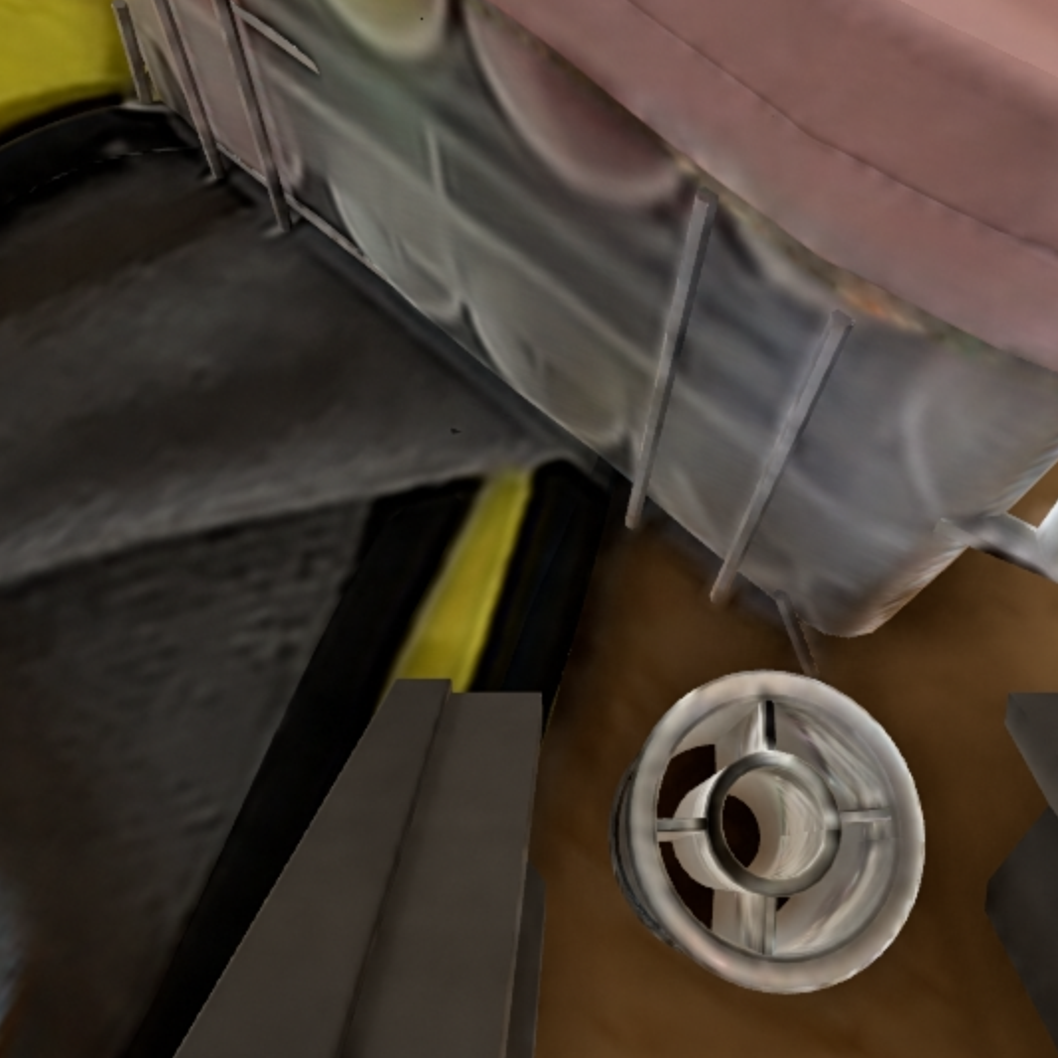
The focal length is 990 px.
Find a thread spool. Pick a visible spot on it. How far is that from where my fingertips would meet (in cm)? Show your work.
Where the fingertips would meet: pixel (769, 801), depth ≈ 8.4 cm
Thread spool: pixel (771, 753), depth ≈ 8.3 cm
Ahead = object depth - fingertip depth = 8.3 - 8.4 = -0.1 cm
Right of the fingertips ≈ 0.0 cm
Down from the fingertips ≈ -0.4 cm
Straight-line distance = sqrt(ahead^2 + right^2 + down^2) = sqrt((-0.1)^2 + 0.0^2 + (-0.4)^2) = 0.4 cm
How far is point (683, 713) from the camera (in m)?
0.083
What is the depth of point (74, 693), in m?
0.108
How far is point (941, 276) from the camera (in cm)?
5.7
